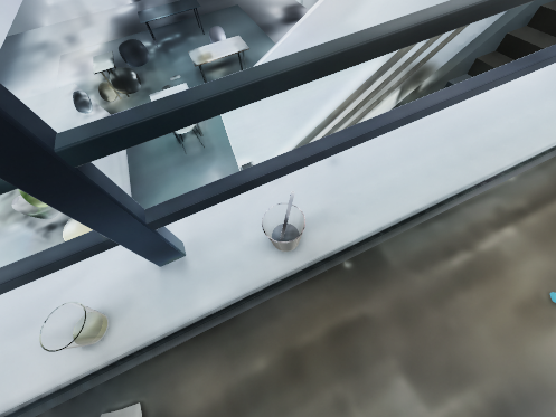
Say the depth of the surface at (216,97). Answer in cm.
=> about 26.9 centimeters
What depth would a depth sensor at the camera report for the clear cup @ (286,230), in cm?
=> about 53.5 centimeters
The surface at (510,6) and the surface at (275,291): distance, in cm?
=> about 63.5 centimeters
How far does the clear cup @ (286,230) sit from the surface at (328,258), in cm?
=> about 11.1 centimeters
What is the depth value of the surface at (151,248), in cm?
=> about 46.1 centimeters
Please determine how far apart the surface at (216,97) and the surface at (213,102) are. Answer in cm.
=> about 0.7 centimeters
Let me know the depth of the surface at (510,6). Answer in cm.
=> about 34.9 centimeters
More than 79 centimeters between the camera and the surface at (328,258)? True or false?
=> false
